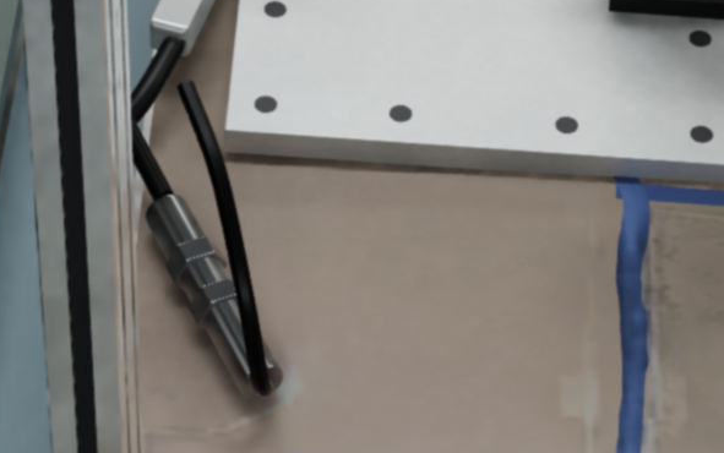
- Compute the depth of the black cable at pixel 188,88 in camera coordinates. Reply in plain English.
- The camera sees the black cable at pixel 188,88 at a depth of 1.57 metres.
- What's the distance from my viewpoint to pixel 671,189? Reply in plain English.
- From the viewpoint of this photo, pixel 671,189 is 1.69 metres away.
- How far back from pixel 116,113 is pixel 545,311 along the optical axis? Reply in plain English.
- Depth-wise, pixel 545,311 exceeds pixel 116,113 by 0.33 metres.
